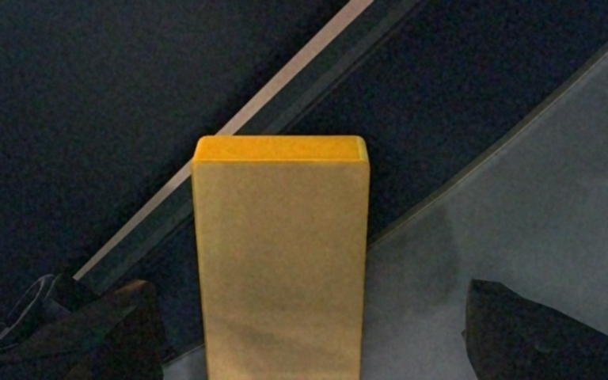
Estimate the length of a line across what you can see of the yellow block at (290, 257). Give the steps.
Actual span ≈ 2.9 cm
Edge pixels: (197, 257), (365, 257)
Span in the image = 365 − 197 = 168 px
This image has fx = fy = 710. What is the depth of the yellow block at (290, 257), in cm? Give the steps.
Depth = focal length × actual span / span in the image = 710 × 2.9 / 168 = 12.3 cm
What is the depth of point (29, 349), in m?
0.101
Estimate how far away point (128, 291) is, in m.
0.123
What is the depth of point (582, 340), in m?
0.102
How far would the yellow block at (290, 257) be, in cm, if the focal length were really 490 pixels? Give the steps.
Depth = focal length × actual span / span in the image = 490 × 2.9 / 168 = 8.5 cm
